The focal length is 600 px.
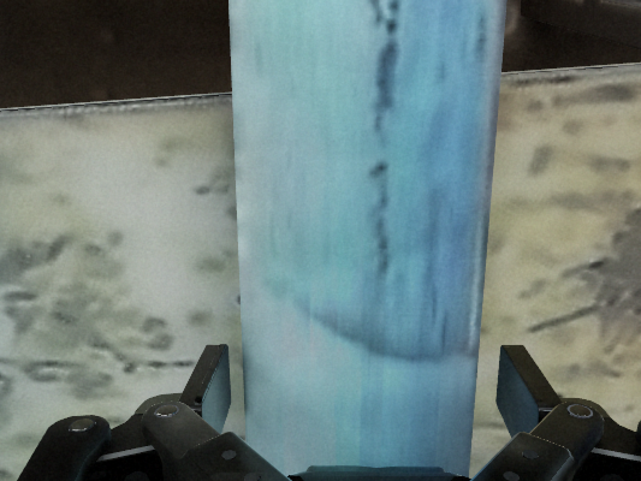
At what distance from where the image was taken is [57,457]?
0.13 meters

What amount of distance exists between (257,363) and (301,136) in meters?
0.07

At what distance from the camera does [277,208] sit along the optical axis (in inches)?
6.88

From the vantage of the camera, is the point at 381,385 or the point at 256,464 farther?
the point at 381,385

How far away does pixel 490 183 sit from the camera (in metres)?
0.17

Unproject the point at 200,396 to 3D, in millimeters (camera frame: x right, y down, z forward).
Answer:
(-31, 40, 156)

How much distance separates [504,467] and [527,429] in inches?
1.85

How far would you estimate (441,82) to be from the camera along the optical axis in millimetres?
164

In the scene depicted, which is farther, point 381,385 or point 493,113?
point 381,385

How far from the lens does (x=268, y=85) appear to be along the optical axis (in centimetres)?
16.5

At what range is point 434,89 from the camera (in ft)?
0.54

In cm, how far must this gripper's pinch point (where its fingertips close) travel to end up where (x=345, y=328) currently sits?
2.3

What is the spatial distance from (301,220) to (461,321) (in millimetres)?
58

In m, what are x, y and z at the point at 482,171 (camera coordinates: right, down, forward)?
(0.047, -0.020, 0.170)

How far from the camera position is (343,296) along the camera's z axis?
182 mm

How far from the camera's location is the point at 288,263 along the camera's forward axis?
179 mm

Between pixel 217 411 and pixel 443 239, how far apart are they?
0.08m

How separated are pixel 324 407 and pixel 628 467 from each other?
9.0cm

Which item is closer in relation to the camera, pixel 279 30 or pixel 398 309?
pixel 279 30

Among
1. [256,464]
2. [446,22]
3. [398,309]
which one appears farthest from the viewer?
[398,309]

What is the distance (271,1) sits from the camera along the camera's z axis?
159mm

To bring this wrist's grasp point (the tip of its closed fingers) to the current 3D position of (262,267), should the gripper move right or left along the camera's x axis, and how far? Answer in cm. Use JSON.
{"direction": "left", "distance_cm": 3.1}

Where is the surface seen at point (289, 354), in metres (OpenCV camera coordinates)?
(-0.010, 0.036, 0.187)

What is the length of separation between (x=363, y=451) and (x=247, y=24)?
137 millimetres

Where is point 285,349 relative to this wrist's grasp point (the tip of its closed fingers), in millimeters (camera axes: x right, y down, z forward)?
(-25, -5, -16)

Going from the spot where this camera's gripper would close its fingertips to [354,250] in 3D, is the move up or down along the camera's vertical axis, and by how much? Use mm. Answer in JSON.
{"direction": "up", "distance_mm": 36}

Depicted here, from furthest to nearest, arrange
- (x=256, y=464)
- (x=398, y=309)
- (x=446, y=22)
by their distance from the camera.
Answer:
(x=398, y=309) > (x=446, y=22) > (x=256, y=464)
